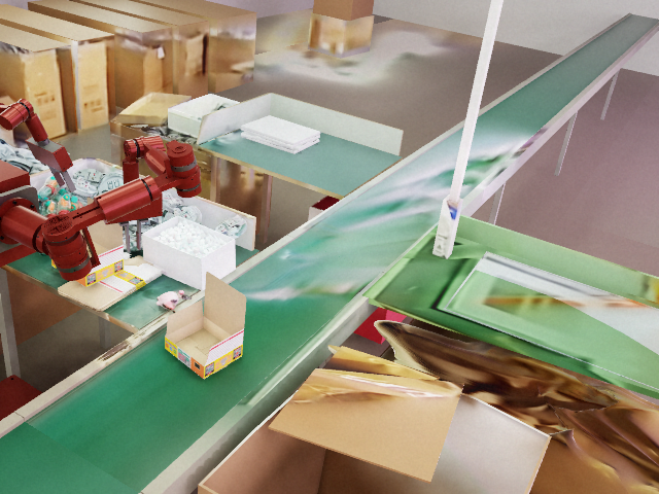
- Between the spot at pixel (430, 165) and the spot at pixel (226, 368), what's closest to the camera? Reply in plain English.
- Of the spot at pixel (430, 165) and the spot at pixel (226, 368), the shallower in depth is the spot at pixel (226, 368).
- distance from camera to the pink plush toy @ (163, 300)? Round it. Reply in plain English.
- The z-distance from the camera to the pink plush toy @ (163, 300) is 7 feet.
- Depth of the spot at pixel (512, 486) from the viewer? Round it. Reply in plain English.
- From the lens, the spot at pixel (512, 486) is about 6 feet away.
